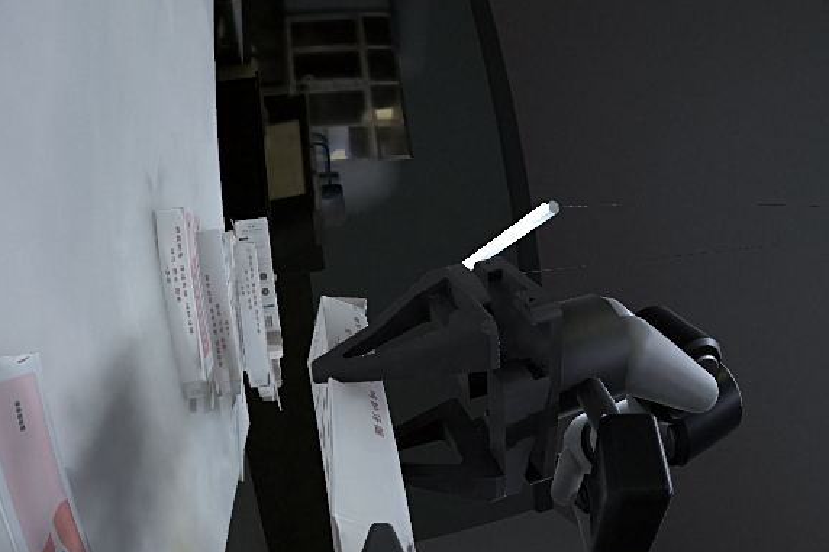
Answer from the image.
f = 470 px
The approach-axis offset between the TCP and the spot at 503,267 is 5.1 in.
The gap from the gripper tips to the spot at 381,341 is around 4.6 in.
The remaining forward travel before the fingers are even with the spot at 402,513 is 1.2 in.
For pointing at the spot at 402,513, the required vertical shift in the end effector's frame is down.
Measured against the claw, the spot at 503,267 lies right.
